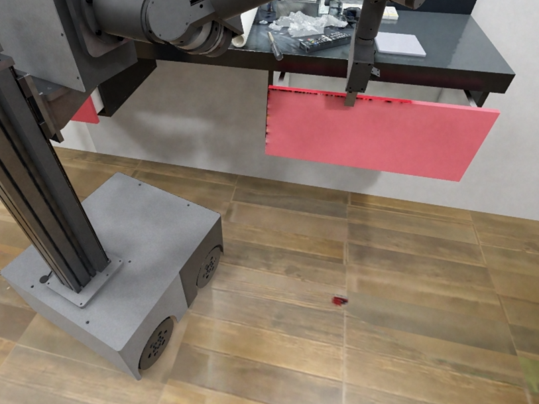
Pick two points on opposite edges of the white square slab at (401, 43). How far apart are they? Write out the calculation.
True span ≈ 12.5 cm
Endpoints: (375, 41), (421, 46)
Apparent span = sqrt((421 - 375)^2 + (46 - 41)^2) = 46 px
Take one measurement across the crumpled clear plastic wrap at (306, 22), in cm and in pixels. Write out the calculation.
True span ≈ 20.1 cm
Endpoints: (270, 27), (337, 18)
Apparent span = sqrt((337 - 270)^2 + (27 - 18)^2) = 68 px
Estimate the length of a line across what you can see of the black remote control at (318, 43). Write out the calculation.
True span ≈ 15.7 cm
Endpoints: (299, 48), (350, 36)
Apparent span = sqrt((350 - 299)^2 + (48 - 36)^2) = 52 px
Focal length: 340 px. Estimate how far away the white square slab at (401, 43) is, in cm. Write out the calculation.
Distance = focal length * true span / apparent span = 340 * 12.5 / 46 = 92.4 cm
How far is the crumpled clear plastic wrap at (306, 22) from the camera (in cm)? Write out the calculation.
Distance = focal length * true span / apparent span = 340 * 20.1 / 68 = 100.5 cm
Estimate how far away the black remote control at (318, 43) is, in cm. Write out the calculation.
Distance = focal length * true span / apparent span = 340 * 15.7 / 52 = 102.7 cm
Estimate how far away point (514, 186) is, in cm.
159.3
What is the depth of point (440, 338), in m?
1.284
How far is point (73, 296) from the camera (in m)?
1.066
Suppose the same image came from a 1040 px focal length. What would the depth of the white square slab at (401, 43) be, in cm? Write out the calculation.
Distance = focal length * true span / apparent span = 1040 * 12.5 / 46 = 282.6 cm
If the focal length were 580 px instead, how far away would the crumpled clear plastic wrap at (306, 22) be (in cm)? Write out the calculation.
Distance = focal length * true span / apparent span = 580 * 20.1 / 68 = 171.4 cm
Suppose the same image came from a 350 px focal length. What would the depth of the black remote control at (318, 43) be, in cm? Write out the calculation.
Distance = focal length * true span / apparent span = 350 * 15.7 / 52 = 105.7 cm
